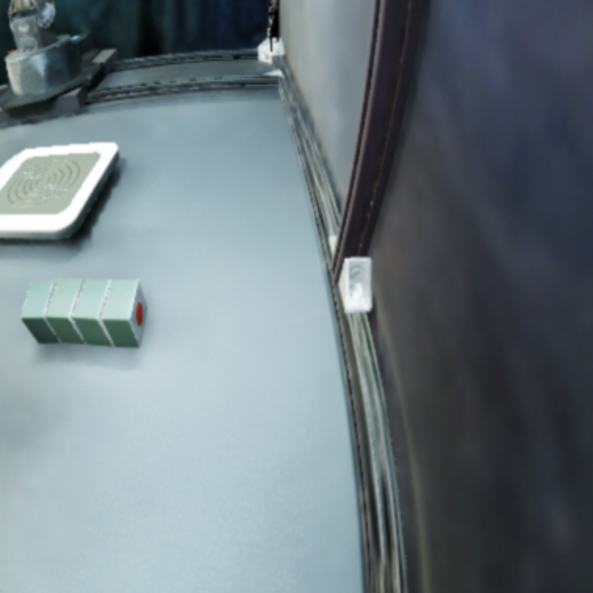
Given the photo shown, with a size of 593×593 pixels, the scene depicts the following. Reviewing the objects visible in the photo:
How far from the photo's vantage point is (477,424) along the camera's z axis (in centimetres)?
14.3

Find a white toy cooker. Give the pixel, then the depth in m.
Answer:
(43, 185), 0.332 m

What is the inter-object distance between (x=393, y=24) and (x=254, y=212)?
9.72 inches

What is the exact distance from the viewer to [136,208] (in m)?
0.36

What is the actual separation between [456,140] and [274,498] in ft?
0.71

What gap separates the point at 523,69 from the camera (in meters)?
0.10

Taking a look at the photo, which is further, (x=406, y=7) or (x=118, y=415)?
(x=118, y=415)

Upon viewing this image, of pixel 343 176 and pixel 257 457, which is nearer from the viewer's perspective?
pixel 257 457

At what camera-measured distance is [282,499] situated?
0.712ft

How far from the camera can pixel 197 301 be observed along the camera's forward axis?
0.991 ft

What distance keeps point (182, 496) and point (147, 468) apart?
29mm

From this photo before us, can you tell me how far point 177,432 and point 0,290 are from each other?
0.23 m

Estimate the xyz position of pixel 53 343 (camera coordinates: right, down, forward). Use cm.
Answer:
(-18.9, 3.9, 26.0)

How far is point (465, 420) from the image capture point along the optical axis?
0.15 m

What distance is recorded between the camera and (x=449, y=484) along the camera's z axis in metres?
0.16

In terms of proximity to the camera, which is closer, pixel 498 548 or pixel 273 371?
pixel 498 548

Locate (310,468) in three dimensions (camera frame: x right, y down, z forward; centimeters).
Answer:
(1.2, 10.9, 23.1)

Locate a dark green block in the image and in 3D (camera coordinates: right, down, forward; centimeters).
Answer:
(39,302), at (-18.8, 0.6, 24.0)

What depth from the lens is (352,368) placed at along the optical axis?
25.8 cm
